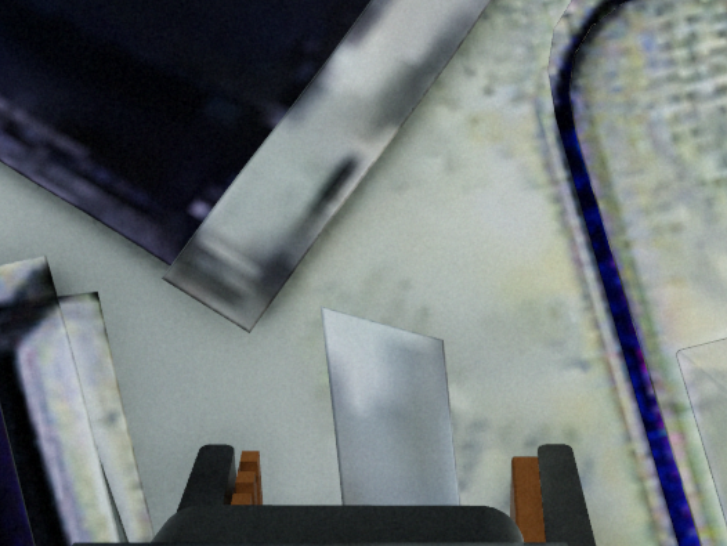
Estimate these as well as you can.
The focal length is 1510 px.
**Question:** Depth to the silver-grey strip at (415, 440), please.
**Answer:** 193mm

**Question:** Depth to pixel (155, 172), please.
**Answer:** 204mm

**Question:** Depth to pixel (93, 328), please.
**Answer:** 200mm

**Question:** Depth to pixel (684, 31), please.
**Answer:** 208mm

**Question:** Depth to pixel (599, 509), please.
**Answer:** 193mm

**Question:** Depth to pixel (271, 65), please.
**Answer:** 207mm

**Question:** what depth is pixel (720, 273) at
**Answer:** 199mm

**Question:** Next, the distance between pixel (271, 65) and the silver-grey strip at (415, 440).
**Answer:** 55mm

